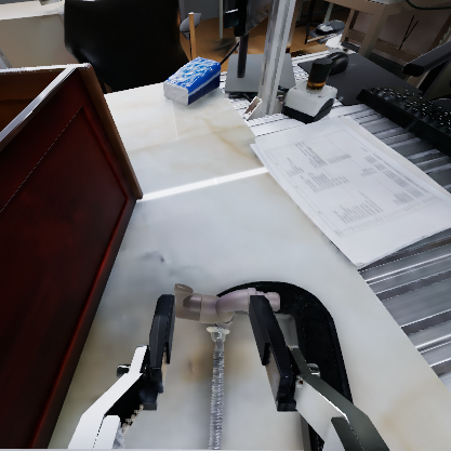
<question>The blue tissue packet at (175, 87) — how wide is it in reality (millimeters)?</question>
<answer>About 98 millimeters.</answer>
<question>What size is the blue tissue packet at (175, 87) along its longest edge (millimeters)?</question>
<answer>About 160 millimeters.</answer>
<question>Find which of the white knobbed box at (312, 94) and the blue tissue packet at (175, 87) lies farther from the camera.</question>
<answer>The blue tissue packet.</answer>
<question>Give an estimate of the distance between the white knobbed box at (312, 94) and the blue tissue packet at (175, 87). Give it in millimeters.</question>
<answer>About 310 millimeters.</answer>
